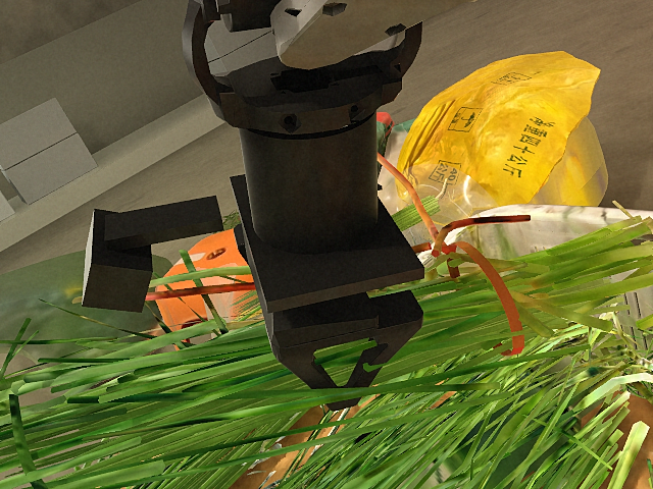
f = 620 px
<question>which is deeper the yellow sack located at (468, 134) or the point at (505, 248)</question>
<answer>The yellow sack located at (468, 134), by depth.</answer>
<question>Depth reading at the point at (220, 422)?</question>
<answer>I'd say 30.6 cm.</answer>
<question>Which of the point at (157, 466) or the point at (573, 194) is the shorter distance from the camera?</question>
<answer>It looks like the point at (157, 466) is nearer.</answer>
